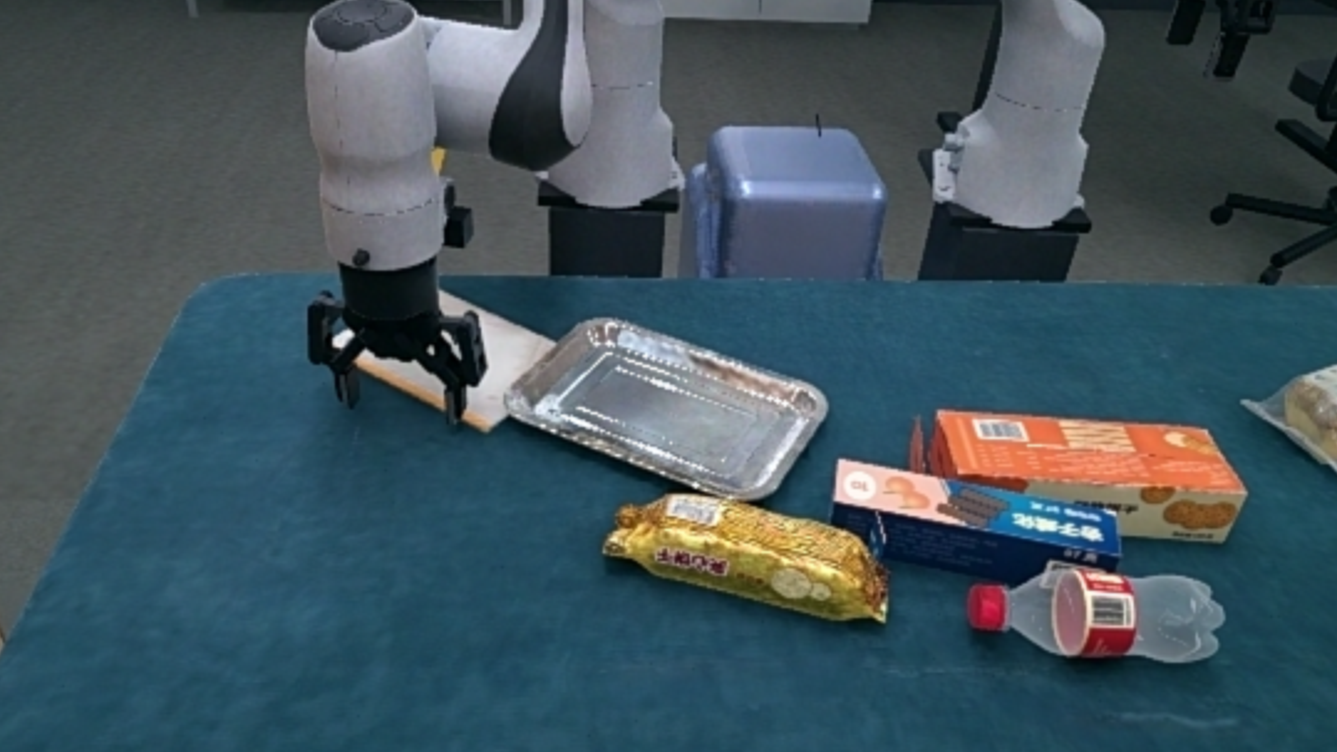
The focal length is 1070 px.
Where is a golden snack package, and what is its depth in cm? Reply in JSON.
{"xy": [747, 539], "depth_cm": 76.6}
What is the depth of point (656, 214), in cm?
129.1
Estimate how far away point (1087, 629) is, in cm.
72.2
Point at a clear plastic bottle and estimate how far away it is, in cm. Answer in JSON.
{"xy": [1134, 604], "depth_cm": 72.6}
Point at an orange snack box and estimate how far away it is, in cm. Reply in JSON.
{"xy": [1162, 462], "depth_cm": 85.8}
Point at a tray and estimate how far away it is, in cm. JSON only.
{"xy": [678, 423], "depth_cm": 95.1}
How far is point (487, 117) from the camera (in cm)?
78.8
